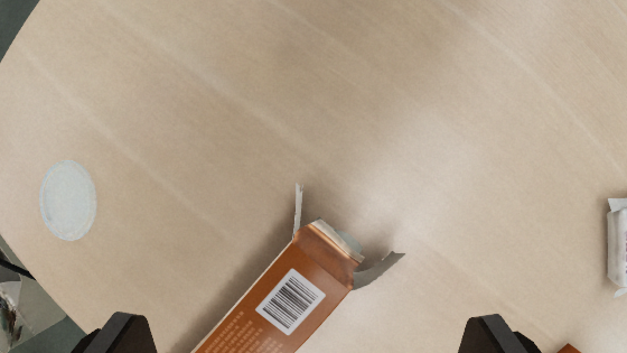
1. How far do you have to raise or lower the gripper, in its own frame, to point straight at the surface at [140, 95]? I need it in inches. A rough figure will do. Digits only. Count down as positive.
-2
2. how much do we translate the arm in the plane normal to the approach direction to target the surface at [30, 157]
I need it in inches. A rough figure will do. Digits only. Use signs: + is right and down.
-11, 0
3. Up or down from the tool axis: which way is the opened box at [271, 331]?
down
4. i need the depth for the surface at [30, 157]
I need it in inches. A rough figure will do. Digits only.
11
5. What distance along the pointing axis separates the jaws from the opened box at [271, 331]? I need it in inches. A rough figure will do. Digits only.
4
